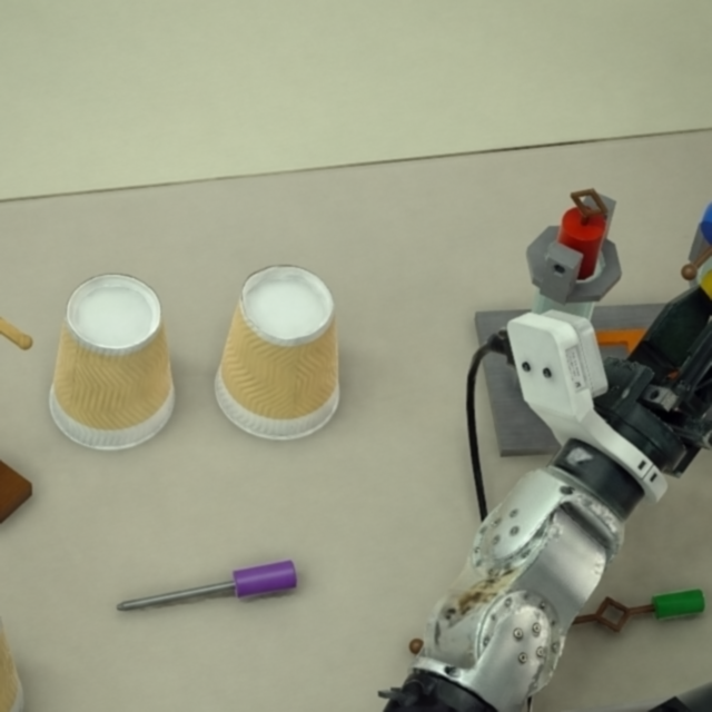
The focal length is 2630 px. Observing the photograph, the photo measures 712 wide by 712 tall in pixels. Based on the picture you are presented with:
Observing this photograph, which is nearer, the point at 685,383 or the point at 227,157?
the point at 685,383

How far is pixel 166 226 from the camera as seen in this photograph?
1.59 meters

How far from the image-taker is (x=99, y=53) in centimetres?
167.3

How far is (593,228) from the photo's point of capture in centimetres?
142.7

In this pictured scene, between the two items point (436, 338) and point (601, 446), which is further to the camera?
point (436, 338)

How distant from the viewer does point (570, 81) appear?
1695mm

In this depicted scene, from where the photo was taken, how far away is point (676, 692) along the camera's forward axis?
143.1 cm

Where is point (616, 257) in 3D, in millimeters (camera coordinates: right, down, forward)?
(145, -55, 1457)

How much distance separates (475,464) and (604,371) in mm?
126

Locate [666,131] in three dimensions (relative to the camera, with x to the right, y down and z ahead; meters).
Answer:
(0.198, -0.143, 1.677)

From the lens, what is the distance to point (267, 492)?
1485mm

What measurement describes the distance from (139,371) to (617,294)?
316mm

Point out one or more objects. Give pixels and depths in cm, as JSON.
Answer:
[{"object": "purple-handled metal rod", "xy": [259, 582], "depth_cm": 143.2}, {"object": "red cylinder", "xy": [584, 228], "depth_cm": 142.6}, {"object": "thin brown rod", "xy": [664, 603], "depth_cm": 144.9}, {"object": "paper cup", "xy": [106, 411], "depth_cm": 146.8}]

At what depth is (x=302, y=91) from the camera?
1.67 m

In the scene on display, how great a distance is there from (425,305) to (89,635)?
0.30 metres

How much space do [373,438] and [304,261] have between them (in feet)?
0.44

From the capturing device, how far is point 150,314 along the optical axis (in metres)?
1.45

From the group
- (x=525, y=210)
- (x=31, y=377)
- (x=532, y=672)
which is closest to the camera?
(x=532, y=672)
